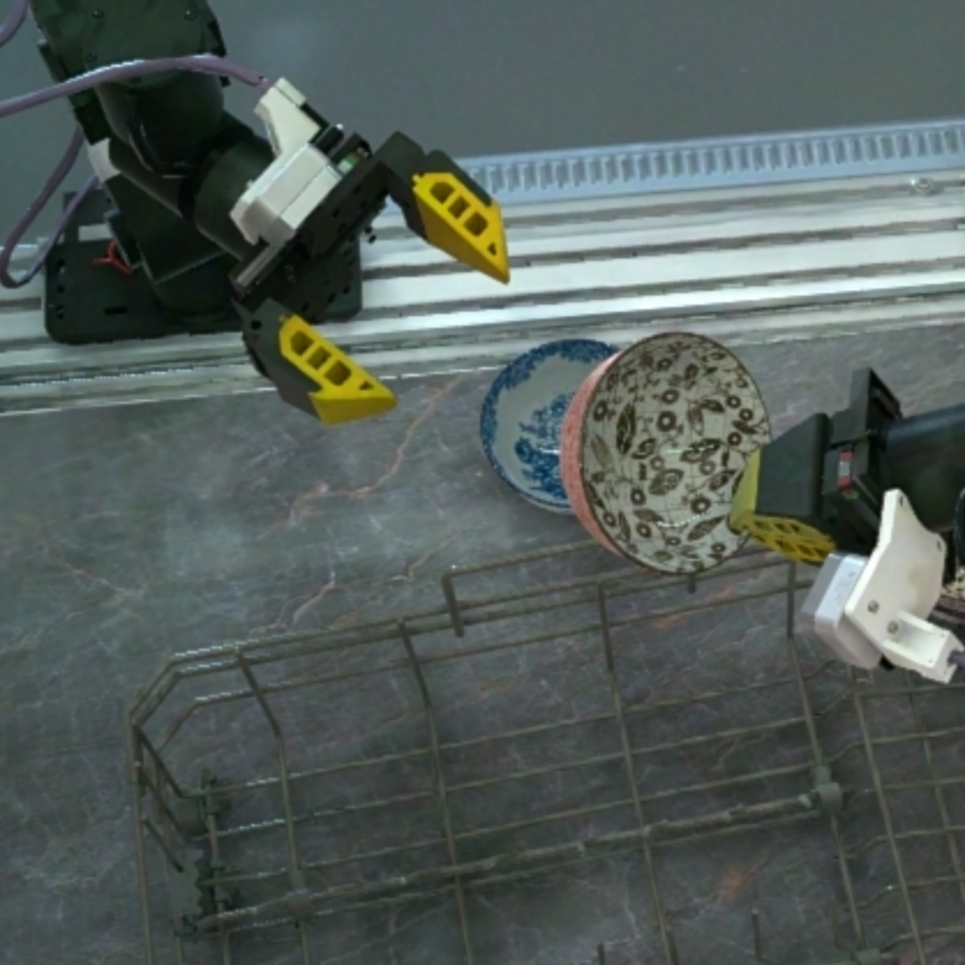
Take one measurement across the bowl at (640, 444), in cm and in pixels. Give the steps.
True size ≈ 11.4 cm
Edge pixels: (638, 565), (689, 332)
Size in the image = sqrt((689 - 638)^2 + (565 - 332)^2) = 239 px
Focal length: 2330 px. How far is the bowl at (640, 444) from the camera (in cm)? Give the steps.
Distance from the camera = focal length * true size / size in the image = 2330 * 11.4 / 239 = 111.1 cm
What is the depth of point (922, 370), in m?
1.50
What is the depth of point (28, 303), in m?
1.51
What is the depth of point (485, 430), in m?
1.42
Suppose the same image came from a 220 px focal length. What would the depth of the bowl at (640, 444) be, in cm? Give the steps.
Distance from the camera = focal length * true size / size in the image = 220 * 11.4 / 239 = 10.5 cm
